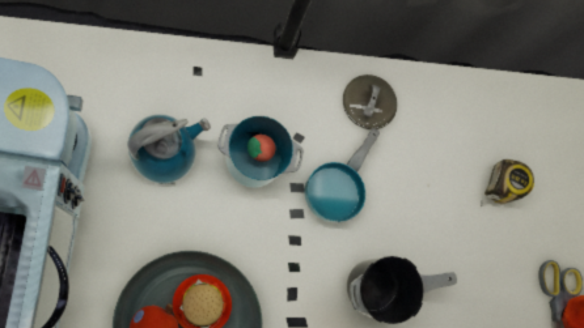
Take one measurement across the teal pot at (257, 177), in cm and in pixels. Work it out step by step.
Real size ≈ 12.2 cm
Opposite edges: (226, 163), (289, 135)
Size in pixels = sqrt((289 - 226)^2 + (163 - 135)^2) = 69 px
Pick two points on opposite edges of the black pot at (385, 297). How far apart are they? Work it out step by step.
Real size ≈ 11.5 cm
Opposite edges: (389, 324), (408, 260)
Size in pixels = sqrt((408 - 389)^2 + (324 - 260)^2) = 67 px
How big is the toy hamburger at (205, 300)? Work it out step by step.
Real size ≈ 7.7 cm
Opposite edges: (186, 320), (219, 287)
Size in pixels = sqrt((219 - 186)^2 + (320 - 287)^2) = 47 px
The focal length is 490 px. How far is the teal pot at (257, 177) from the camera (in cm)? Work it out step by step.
Distance from the camera = focal length * real size / size in pixels = 490 * 12.2 / 69 = 86.6 cm
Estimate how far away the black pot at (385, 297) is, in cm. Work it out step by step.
Distance from the camera = focal length * real size / size in pixels = 490 * 11.5 / 67 = 84.1 cm
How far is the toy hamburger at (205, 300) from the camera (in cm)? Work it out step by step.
Distance from the camera = focal length * real size / size in pixels = 490 * 7.7 / 47 = 80.3 cm
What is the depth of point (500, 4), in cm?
145.7
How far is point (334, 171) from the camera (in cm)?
93.2
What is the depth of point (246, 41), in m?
1.787
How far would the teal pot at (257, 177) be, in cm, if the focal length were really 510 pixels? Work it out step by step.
Distance from the camera = focal length * real size / size in pixels = 510 * 12.2 / 69 = 90.2 cm
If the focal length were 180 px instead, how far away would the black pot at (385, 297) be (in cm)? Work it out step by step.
Distance from the camera = focal length * real size / size in pixels = 180 * 11.5 / 67 = 30.9 cm
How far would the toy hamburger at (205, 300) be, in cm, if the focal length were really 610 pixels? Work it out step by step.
Distance from the camera = focal length * real size / size in pixels = 610 * 7.7 / 47 = 99.9 cm
